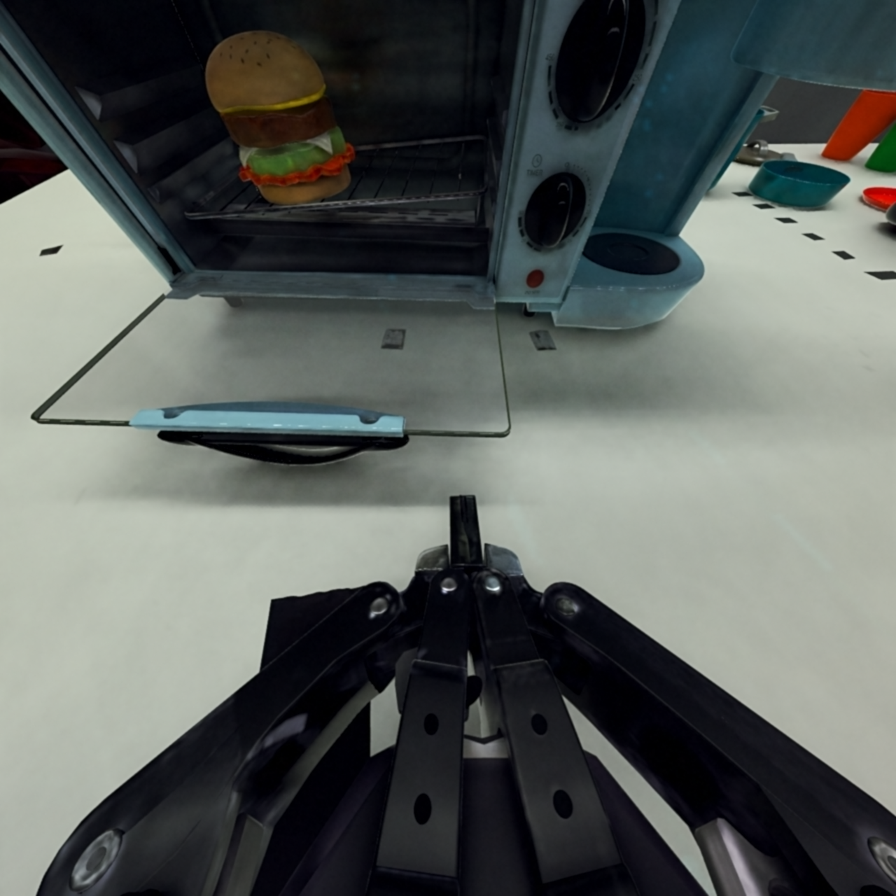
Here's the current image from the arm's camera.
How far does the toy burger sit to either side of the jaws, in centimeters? Best guess: 10.2 centimetres to the left.
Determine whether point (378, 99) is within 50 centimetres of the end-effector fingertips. yes
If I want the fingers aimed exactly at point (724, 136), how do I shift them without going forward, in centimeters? Shift it 21.0 centimetres to the right and 20.2 centimetres up.
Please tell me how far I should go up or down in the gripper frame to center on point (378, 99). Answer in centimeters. The gripper's vertical error to point (378, 99), expressed in its own frame, is 24.2 centimetres up.
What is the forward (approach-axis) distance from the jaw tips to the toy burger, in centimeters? I'd say 13.3 centimetres.
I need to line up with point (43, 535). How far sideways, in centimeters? Estimate: 23.6 centimetres to the left.
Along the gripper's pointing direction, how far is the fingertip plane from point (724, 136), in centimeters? Around 20.4 centimetres forward.
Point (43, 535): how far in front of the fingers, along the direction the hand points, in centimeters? Something like 1.8 centimetres.
